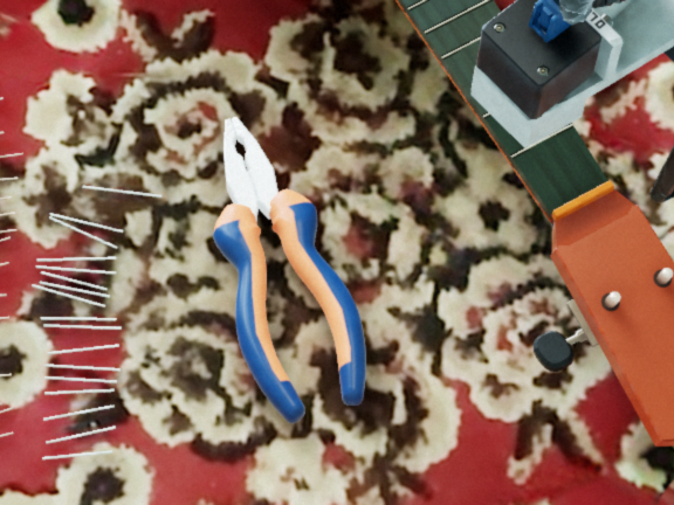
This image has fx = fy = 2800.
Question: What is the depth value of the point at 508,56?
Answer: 0.92 m

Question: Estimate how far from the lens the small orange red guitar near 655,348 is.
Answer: 1.28 m

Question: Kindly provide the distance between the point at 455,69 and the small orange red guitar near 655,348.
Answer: 0.16 m

